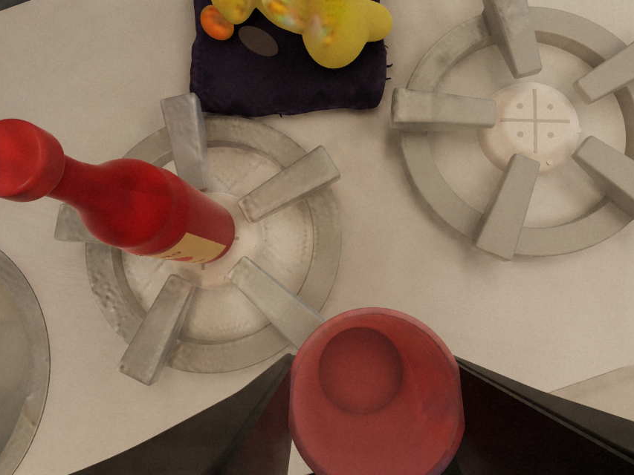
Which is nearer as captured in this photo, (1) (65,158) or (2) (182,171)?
(1) (65,158)

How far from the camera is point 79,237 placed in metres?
0.179

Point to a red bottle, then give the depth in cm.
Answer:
(189,229), 13.1 cm

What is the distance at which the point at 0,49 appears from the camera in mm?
221

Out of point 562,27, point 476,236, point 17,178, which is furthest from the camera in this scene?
point 562,27

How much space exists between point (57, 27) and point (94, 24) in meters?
0.022

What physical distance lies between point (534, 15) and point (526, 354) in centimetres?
17.3

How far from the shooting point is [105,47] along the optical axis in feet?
0.710

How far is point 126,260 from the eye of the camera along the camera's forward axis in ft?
0.653

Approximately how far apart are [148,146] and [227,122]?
4.3 centimetres

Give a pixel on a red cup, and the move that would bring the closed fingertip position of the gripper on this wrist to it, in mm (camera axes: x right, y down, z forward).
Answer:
[340, 421], offset (-6, 23, 15)

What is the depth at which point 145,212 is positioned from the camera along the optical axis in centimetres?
11.0

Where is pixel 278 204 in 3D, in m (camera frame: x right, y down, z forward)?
(-0.018, -0.015, 0.174)

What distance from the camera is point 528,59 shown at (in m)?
0.175

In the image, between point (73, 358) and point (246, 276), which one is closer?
point (246, 276)

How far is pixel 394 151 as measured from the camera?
7.75 inches

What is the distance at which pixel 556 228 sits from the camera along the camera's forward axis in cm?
17.7

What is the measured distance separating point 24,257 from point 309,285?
0.155m

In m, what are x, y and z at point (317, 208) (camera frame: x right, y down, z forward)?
(0.001, -0.015, 0.187)
